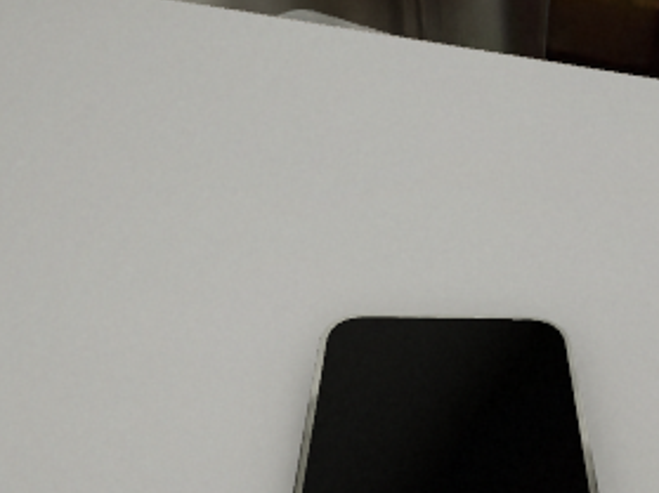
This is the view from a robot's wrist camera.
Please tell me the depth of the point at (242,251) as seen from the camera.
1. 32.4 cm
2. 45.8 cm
1. 32.4 cm
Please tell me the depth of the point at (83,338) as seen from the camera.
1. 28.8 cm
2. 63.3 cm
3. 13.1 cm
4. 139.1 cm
1. 28.8 cm
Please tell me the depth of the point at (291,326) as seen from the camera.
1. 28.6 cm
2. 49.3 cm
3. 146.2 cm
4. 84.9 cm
1. 28.6 cm
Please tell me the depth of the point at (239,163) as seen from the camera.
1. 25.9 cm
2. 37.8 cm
2. 37.8 cm
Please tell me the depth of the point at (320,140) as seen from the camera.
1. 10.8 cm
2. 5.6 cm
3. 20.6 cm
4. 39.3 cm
4. 39.3 cm
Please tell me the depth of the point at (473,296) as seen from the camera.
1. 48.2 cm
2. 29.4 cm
2. 29.4 cm
